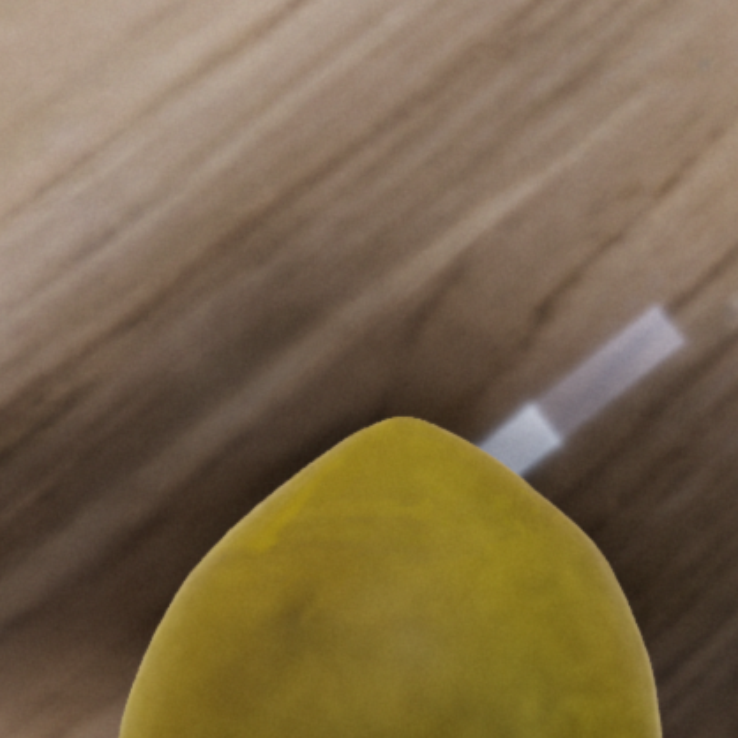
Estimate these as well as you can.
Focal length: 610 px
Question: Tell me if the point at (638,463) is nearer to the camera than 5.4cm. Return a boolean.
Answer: false

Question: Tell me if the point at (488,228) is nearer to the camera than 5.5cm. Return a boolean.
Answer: false

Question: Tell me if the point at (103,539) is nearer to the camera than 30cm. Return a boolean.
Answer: true

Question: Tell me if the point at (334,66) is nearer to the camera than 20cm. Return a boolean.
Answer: true

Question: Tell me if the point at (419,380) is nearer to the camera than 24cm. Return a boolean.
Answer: true

